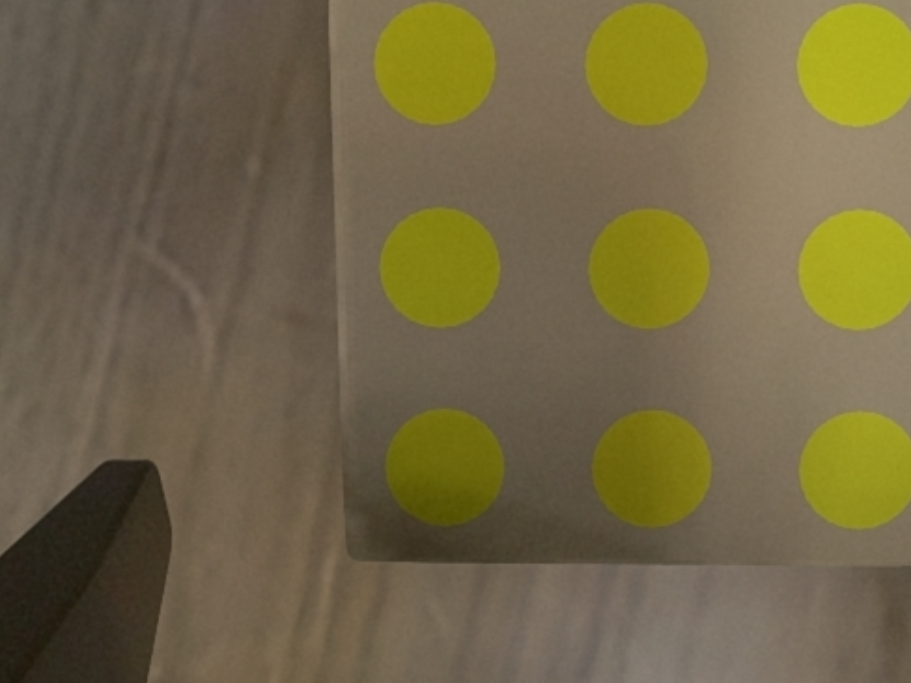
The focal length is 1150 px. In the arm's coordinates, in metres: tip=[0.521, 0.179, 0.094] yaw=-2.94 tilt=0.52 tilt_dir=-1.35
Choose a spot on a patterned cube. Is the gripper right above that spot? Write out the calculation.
Patterned cube: pixel (633, 333)
Going straight down, the gripper lands at: (653, 485)
Error right in the picture ≈ -0.002 m
Error up in the picture ≈ 0.015 m
Picture right, in the arm's axes = (cos(yaw), sin(yaw)) = (cos(-2.94), sin(-2.94)) = (-0.980, -0.200)
Picture up, in the arm's axes = (-sin(yaw), cos(yaw)) = (0.200, -0.980)
Move = error right * picture right + error up * picture up = -0.002 * (-0.980, -0.200) + 0.015 * (0.200, -0.980) = (0.005, -0.014) m
New position = tip + move = (0.521, 0.179) + (0.005, -0.014) = (0.526, 0.165) m
Distance to move = sqrt(0.005^2 + (-0.014)^2) = 0.015 m
Lined up (within 0.02 m)? 0.015 < 0.02, so yes
